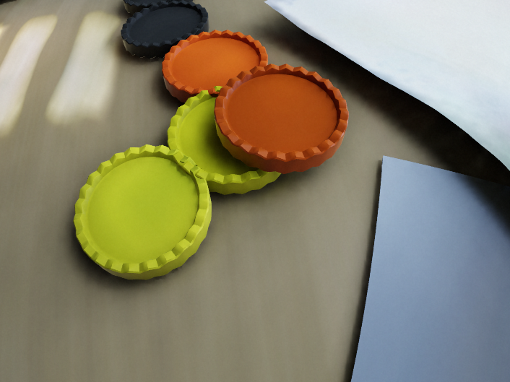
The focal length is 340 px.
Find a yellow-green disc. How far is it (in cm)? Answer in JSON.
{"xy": [148, 203], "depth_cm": 7.5}
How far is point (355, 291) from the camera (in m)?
0.072
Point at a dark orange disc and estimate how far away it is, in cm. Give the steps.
Pixel: (271, 111)
Edge pixels: (213, 109), (346, 126)
Span in the image = √((346 - 213)² + (126 - 109)²) = 134 px
Physical span ≈ 3.2 cm
Distance from the camera = focal length × physical span / span in the image = 340 × 3.2 / 134 = 8.1 cm
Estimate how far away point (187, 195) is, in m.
0.076
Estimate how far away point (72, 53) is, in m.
0.112
